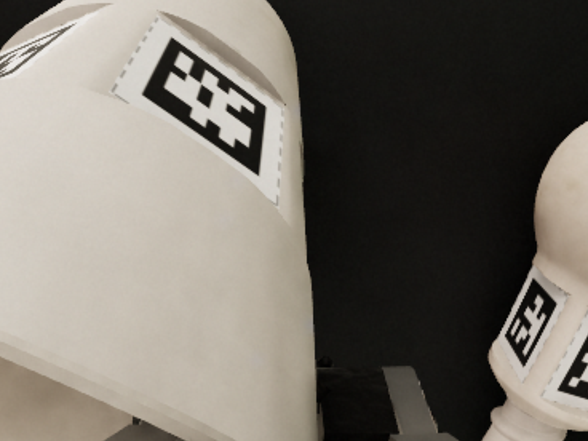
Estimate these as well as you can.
> Pick the farther one: pixel [353, 194] or pixel [53, 85].
pixel [353, 194]
> What's the range from the camera to pixel [258, 0]?
111 mm
> How do pixel [390, 45] and pixel [302, 334] compare, which is closer to the camera?
pixel [302, 334]
> Please verify whether the lens is less than 300 mm from pixel [464, 325]. Return a boolean.
true
> Tell me the distance between pixel [390, 45] and pixel [464, 150].
38 mm
> Pixel [464, 150] is how far from the camera?
161 mm
